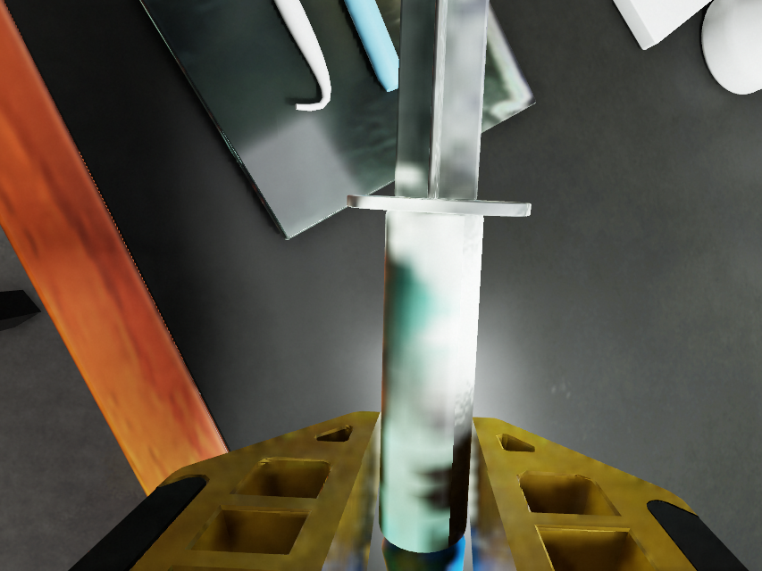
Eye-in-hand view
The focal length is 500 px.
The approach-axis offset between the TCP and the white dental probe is 81 millimetres.
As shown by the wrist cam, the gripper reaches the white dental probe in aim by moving up.
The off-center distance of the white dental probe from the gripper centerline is 36 millimetres to the left.
